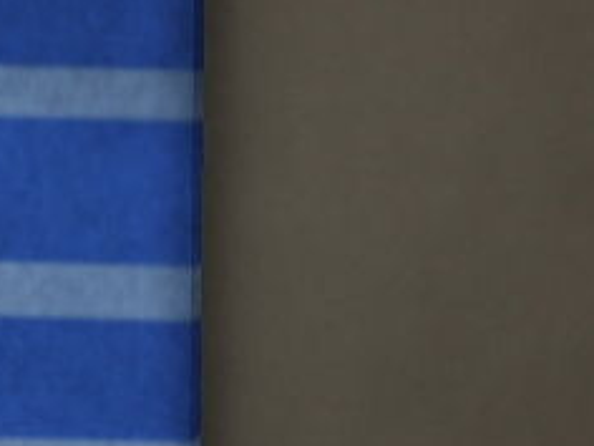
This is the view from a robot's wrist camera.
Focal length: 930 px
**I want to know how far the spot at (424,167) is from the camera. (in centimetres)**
12.8 centimetres

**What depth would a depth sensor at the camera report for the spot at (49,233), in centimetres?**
12.4 centimetres

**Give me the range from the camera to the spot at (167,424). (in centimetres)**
12.7 centimetres

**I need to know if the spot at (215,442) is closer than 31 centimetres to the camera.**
yes

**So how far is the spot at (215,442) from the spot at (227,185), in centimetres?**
3.7 centimetres

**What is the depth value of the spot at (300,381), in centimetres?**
13.1 centimetres

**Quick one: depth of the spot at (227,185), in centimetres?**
12.8 centimetres

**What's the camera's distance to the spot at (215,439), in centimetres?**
13.2 centimetres

